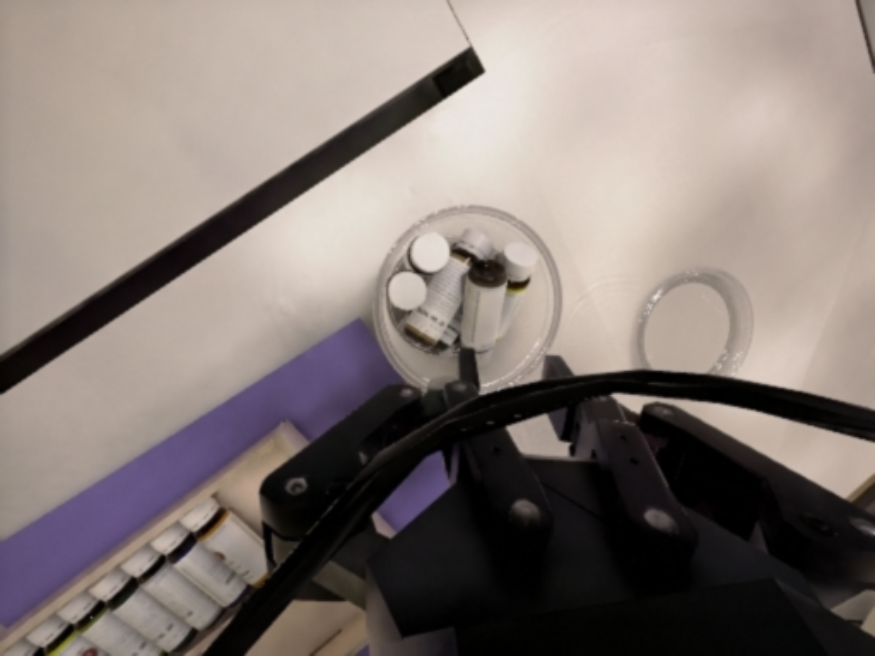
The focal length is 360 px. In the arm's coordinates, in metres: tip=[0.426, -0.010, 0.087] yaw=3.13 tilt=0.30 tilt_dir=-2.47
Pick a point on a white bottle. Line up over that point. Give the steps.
White bottle: at (475, 330)
Spot straight below the gripper: (457, 336)
Gap right in the image ≈ 0.005 m
Gap up in the image ≈ 0.008 m
Image right, in the arm's axes = (cos(yaw), sin(yaw)) = (cos(3.13), sin(3.13)) = (-1.000, 0.012)
Image up, in the arm's axes = (-sin(yaw), cos(yaw)) = (-0.012, -1.000)
Move = gap right · image right + gap up · image up = 0.005 · (-1.000, 0.012) + 0.008 · (-0.012, -1.000) = (-0.005, -0.008) m
Target = tip + move = (0.426, -0.010) + (-0.005, -0.008) = (0.421, -0.018) m
Length of the move = √((-0.005)² + (-0.008)²) = 0.009 m
Already lined up (within 0.02 m)? 0.009 < 0.02, so yes
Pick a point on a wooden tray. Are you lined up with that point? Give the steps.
Wooden tray: at (240, 494)
Spot straight below the gripper: (457, 336)
Gap right in the image ≈ -0.150 m
Gap up in the image ≈ -0.133 m
Image right, in the arm's axes = (cos(yaw), sin(yaw)) = (cos(3.13), sin(3.13)) = (-1.000, 0.012)
Image up, in the arm's axes = (-sin(yaw), cos(yaw)) = (-0.012, -1.000)
Move = gap right · image right + gap up · image up = -0.150 · (-1.000, 0.012) + (-0.133) · (-0.012, -1.000) = (0.152, 0.131) m
Target = tip + move = (0.426, -0.010) + (0.152, 0.131) = (0.578, 0.121) m
Length of the move = √(0.152² + 0.131²) = 0.201 m
Lined up (within 0.02 m)? 0.201 ≥ 0.02, so no
